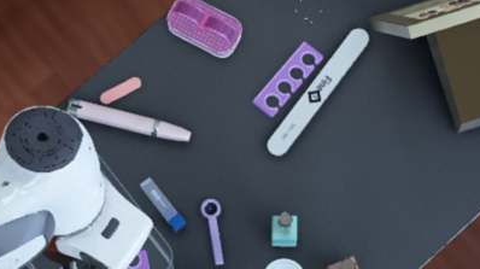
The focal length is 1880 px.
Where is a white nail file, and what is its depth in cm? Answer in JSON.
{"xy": [361, 40], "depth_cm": 209.9}
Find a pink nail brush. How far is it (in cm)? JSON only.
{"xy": [181, 23], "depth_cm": 209.0}
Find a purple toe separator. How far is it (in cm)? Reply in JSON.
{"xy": [287, 66], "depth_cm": 208.9}
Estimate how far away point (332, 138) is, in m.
2.072
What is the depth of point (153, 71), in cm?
209.5
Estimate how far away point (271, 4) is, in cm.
212.0
